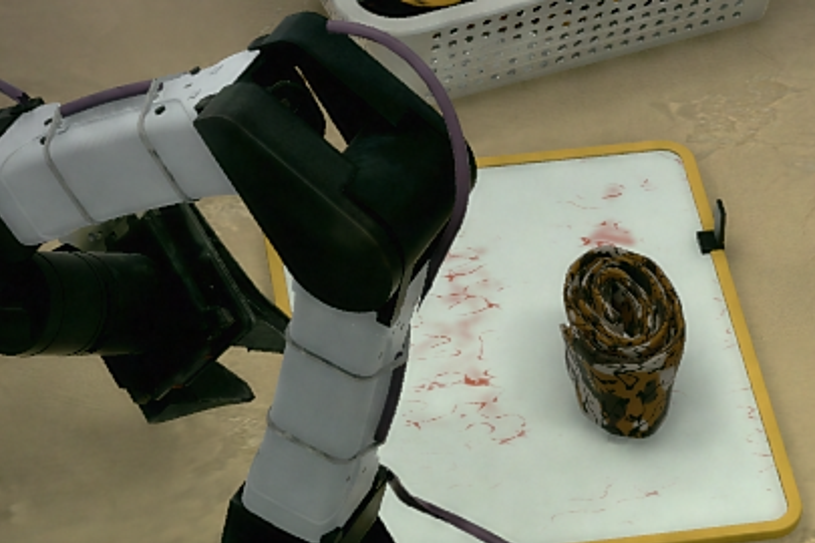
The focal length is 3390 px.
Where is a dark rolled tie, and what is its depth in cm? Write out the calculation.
Pixel: (657, 326)
Endpoints: (612, 434), (630, 251)
Size in the image = √((630 − 612)² + (434 − 251)²) = 184 px
Real size ≈ 11.4 cm
Distance = focal length × real size ÷ size in the image = 3390 × 11.4 ÷ 184 = 210.0 cm
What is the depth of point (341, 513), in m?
1.80
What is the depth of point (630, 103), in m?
2.31
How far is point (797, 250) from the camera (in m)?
2.21
